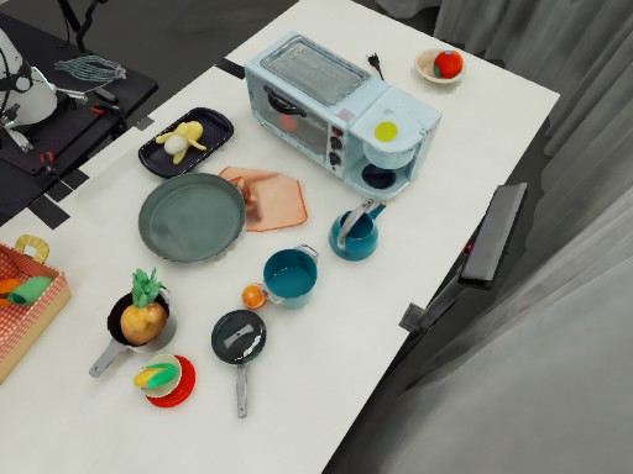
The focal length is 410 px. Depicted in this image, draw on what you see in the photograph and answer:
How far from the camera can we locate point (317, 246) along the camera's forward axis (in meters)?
0.97

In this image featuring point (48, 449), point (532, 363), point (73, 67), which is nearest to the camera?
point (532, 363)

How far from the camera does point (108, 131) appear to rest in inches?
46.90

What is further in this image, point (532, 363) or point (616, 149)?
point (616, 149)

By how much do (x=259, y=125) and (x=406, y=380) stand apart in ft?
3.63

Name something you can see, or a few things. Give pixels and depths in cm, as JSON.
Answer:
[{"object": "teal kettle", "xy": [346, 228], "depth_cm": 86.0}, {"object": "grey pot", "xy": [118, 341], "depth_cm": 76.5}, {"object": "lidded frying pan", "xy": [246, 343], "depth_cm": 81.4}, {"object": "grey-green plate", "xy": [208, 205], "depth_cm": 100.8}, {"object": "light blue toaster oven", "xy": [390, 125], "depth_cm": 88.0}, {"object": "orange cloth", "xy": [267, 212], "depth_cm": 100.5}]

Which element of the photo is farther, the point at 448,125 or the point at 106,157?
the point at 448,125

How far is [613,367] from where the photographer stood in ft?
0.84

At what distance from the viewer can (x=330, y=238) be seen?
3.114 feet

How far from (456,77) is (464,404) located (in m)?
1.01

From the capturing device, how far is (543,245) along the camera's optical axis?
1.53m

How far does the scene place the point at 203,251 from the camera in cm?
94.6

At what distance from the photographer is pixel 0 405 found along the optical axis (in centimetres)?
78.1

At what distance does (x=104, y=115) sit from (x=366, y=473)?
121.7 cm

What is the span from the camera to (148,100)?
2278 mm

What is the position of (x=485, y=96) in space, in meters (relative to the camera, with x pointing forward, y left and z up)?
(1.234, -0.514, 0.428)

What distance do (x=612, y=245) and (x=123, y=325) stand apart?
805 millimetres

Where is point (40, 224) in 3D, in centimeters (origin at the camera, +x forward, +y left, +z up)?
(97.6, 66.6, 3.1)
